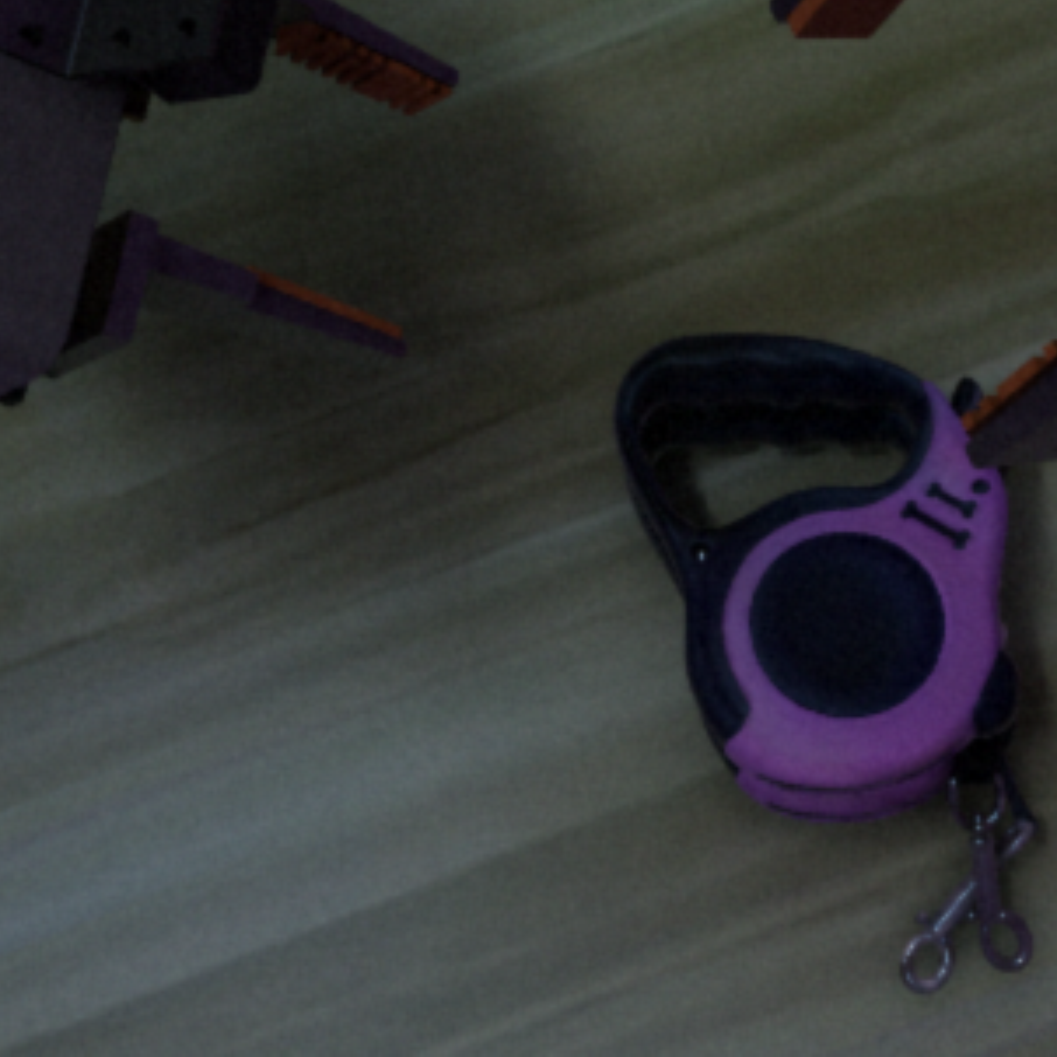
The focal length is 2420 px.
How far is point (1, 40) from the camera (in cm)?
45.4
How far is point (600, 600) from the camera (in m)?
0.678
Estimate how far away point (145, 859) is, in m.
0.669
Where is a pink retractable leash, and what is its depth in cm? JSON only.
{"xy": [873, 670], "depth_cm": 59.8}
